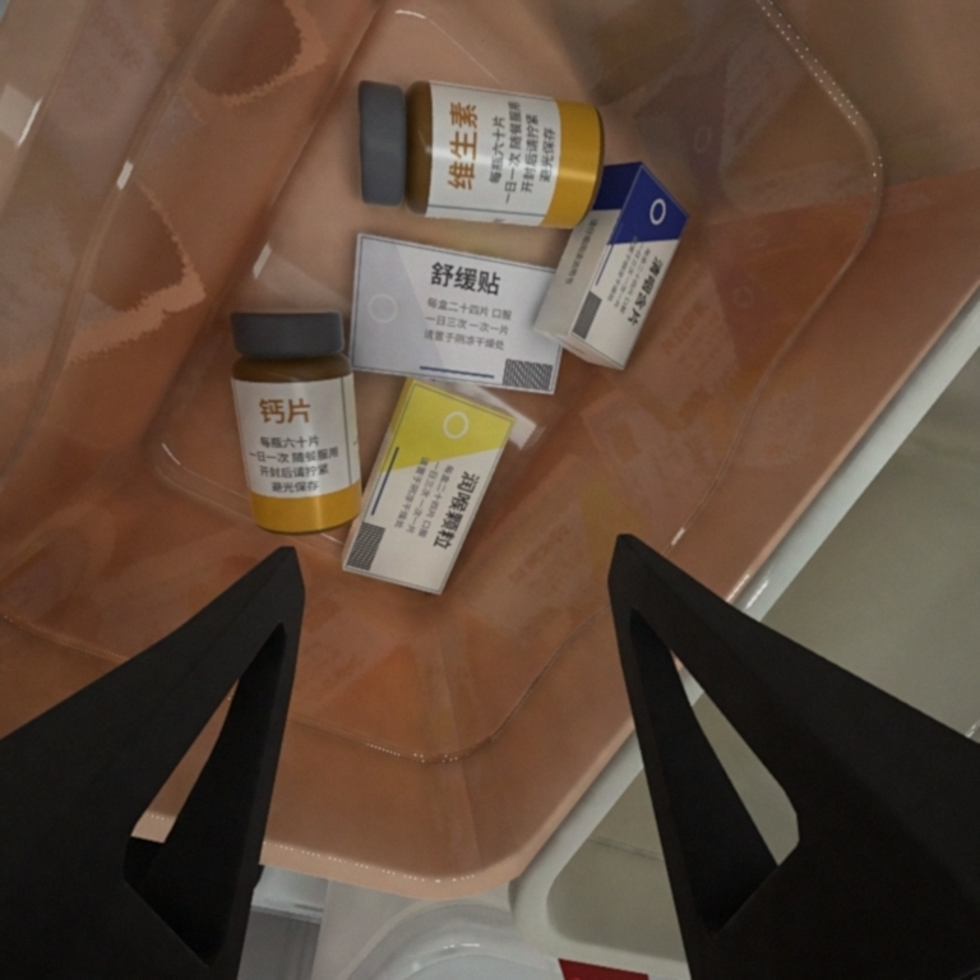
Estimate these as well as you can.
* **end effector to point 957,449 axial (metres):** 0.179
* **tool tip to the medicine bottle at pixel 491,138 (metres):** 0.190
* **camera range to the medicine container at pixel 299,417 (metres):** 0.240
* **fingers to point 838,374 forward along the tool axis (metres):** 0.081
